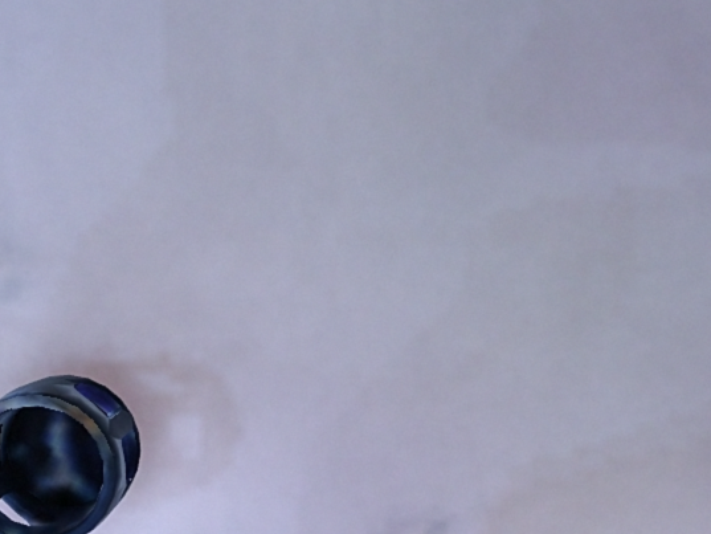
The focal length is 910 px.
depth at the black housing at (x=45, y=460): 4.0 inches.
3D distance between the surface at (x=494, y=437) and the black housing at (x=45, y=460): 2.0 inches.
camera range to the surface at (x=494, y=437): 4.0 inches.
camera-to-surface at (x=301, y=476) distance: 4.0 inches.
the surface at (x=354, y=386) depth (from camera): 4.0 inches.
